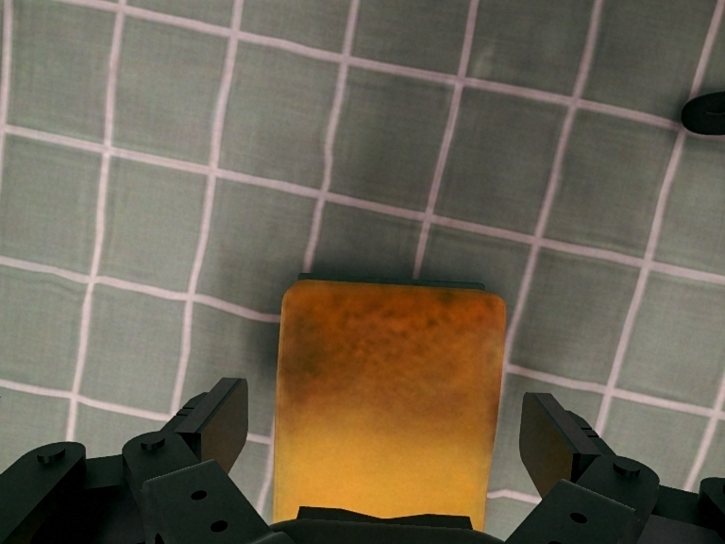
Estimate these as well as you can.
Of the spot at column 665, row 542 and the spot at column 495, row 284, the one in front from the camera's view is the spot at column 665, row 542.
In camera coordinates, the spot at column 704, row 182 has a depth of 15.7 centimeters.
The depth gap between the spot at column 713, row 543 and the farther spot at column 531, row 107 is 6.6 centimeters.
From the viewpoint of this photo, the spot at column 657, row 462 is 17.0 centimeters away.
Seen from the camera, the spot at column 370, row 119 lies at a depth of 15.8 centimeters.
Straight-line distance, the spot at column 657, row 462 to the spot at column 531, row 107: 13.6 centimeters.
